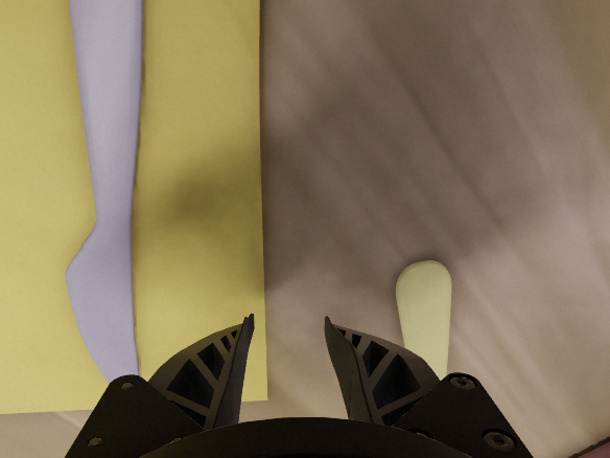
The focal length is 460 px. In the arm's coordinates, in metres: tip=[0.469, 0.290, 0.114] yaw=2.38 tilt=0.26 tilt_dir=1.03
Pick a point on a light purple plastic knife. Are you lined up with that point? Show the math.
Light purple plastic knife: at (90, 276)
Where the gripper would land: (292, 280)
Error right in the picture ≈ -0.074 m
Error up in the picture ≈ 0.008 m
Picture right, in the arm's axes = (cos(yaw), sin(yaw)) = (cos(2.38), sin(2.38)) = (-0.724, 0.690)
Picture up, in the arm's axes = (-sin(yaw), cos(yaw)) = (-0.690, -0.724)
Move = error right * picture right + error up * picture up = -0.074 * (-0.724, 0.690) + 0.008 * (-0.690, -0.724) = (0.048, -0.057) m
New position = tip + move = (0.469, 0.290) + (0.048, -0.057) = (0.517, 0.233) m
Distance to move = sqrt(0.048^2 + (-0.057)^2) = 0.075 m
Lined up (within 0.02 m)? 0.075 >= 0.02, so no
